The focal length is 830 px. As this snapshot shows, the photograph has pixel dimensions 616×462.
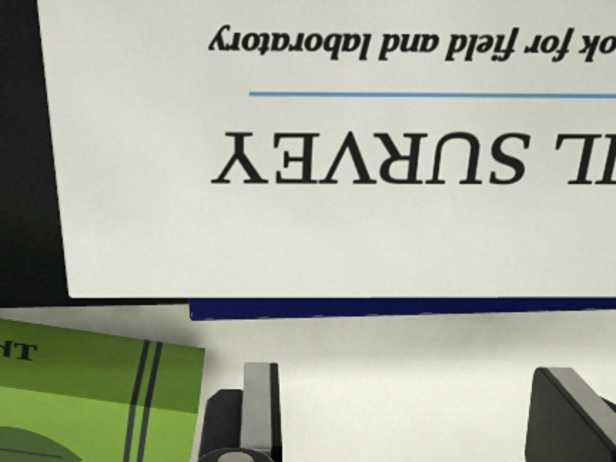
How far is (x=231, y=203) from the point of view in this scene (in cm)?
18.0

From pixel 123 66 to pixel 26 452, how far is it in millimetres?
190

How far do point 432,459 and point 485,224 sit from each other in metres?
0.21

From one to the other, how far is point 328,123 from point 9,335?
194 millimetres

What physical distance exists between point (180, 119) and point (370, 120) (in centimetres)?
3.9

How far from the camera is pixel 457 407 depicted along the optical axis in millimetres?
357

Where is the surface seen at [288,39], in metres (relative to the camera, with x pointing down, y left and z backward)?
(-0.038, 0.004, -0.166)

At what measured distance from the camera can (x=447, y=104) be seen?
0.17m

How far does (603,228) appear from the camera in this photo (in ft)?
0.62

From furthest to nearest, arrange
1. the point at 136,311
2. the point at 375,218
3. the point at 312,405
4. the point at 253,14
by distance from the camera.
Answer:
1. the point at 312,405
2. the point at 136,311
3. the point at 375,218
4. the point at 253,14

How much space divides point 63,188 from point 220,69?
4.2cm

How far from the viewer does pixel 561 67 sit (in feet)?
0.57

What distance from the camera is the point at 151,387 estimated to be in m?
0.30

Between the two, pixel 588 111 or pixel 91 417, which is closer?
pixel 588 111

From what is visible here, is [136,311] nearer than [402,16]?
No

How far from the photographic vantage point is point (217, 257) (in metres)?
0.18

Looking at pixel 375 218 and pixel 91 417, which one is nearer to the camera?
pixel 375 218

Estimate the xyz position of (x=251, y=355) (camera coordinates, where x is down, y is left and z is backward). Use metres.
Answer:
(0.051, 0.023, -0.341)

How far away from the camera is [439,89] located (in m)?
0.17

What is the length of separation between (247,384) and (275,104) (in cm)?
5.8

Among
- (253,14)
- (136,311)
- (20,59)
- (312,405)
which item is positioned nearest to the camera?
(253,14)

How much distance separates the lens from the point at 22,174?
0.981ft

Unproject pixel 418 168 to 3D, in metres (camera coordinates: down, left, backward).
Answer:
(-0.013, -0.023, -0.180)
